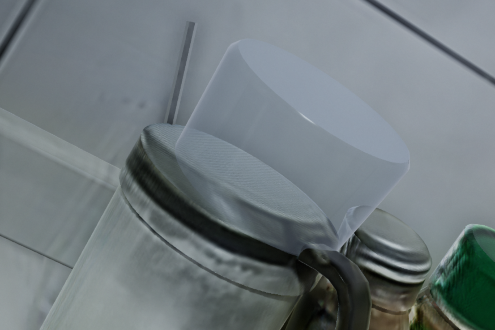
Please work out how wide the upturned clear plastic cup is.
about 66 mm

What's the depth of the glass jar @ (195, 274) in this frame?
about 284 mm

